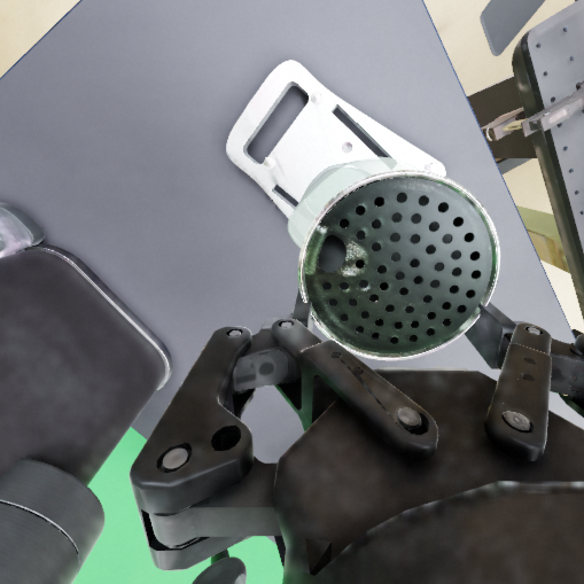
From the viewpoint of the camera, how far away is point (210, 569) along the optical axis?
17.03 inches

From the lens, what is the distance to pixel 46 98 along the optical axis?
36.3 centimetres

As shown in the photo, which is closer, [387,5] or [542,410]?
[542,410]

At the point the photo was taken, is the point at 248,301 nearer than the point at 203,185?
No

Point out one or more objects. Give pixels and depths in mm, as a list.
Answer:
- round drip tray (398,173): 108 mm
- mounting plate (331,137): 321 mm

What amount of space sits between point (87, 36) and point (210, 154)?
0.539ft

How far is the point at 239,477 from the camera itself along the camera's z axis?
70 mm

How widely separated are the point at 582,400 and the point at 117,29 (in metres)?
0.488

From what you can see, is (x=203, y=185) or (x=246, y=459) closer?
(x=246, y=459)

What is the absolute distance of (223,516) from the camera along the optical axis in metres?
0.069

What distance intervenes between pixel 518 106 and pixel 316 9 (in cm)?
66.0

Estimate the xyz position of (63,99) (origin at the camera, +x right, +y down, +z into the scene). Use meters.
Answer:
(-0.252, -0.224, 0.361)

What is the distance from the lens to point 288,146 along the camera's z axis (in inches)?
13.03

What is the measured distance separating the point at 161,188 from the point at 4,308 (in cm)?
19.6

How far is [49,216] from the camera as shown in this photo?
1.394ft

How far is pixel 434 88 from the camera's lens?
0.303m

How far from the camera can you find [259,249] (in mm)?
412

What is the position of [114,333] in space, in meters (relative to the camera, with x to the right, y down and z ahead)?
(-0.224, 0.047, 0.437)
